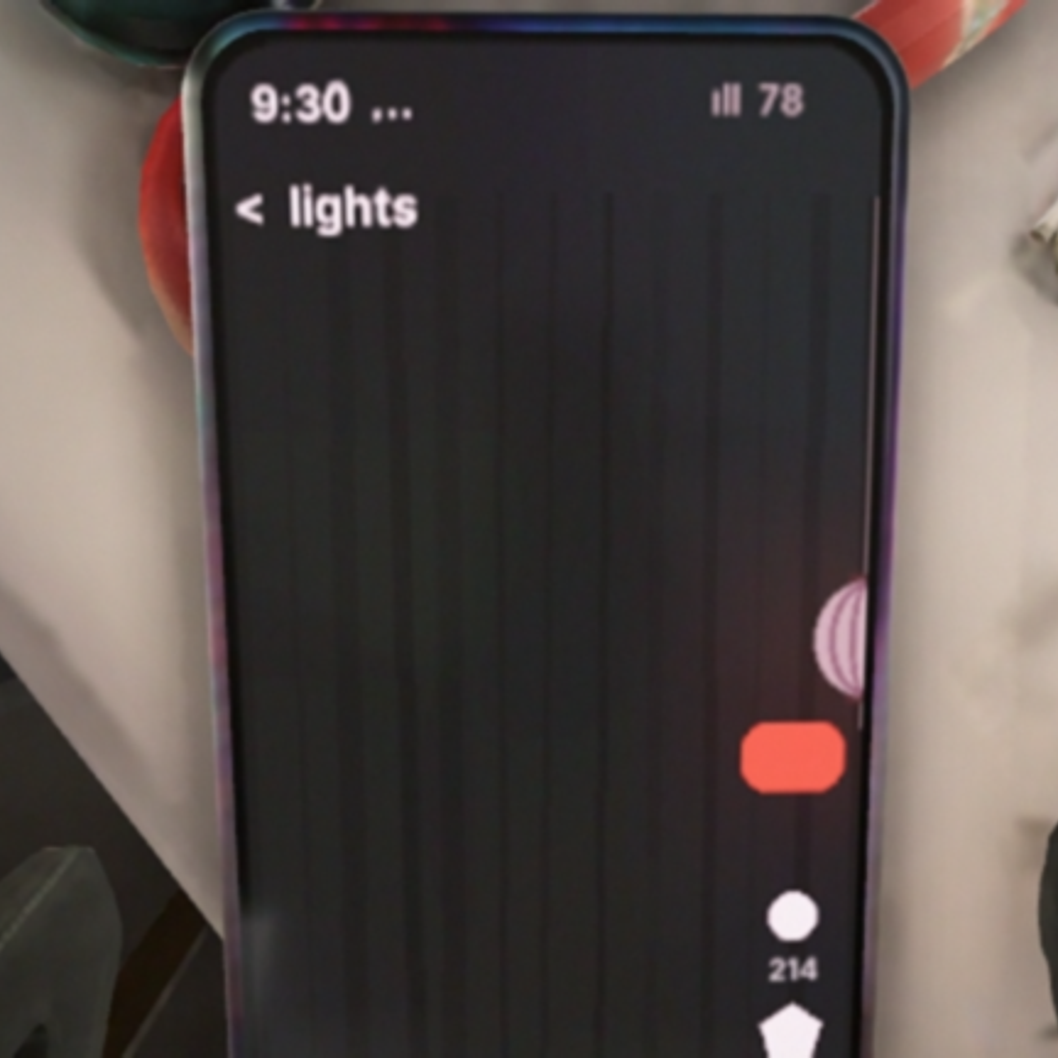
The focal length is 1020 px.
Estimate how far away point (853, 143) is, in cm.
10.1
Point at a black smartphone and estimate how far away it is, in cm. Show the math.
Pixel: (640, 390)
Edge pixels: (203, 533), (896, 533)
Size in pixels = 896 - 203 = 693 px
Physical size ≈ 7.1 cm
Depth = focal length * physical size / size in pixels = 1020 * 7.1 / 693 = 10.5 cm
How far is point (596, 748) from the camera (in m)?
0.108
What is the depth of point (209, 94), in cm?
9.9
